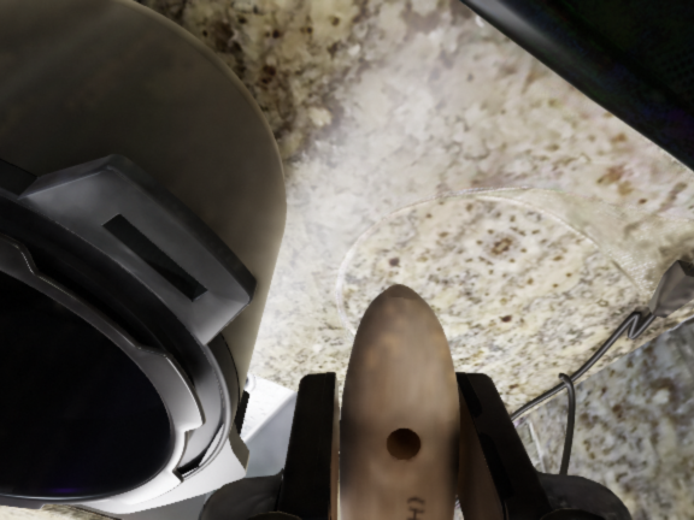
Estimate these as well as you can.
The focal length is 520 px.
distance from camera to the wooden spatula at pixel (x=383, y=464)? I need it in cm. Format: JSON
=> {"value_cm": 8.8}
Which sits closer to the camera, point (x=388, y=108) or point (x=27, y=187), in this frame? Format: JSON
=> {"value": "point (x=27, y=187)"}
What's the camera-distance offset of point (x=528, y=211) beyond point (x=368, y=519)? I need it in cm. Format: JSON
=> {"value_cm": 28.1}
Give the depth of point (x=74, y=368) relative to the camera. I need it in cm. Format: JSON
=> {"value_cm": 34.0}
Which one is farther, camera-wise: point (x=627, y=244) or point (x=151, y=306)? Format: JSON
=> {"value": "point (x=627, y=244)"}
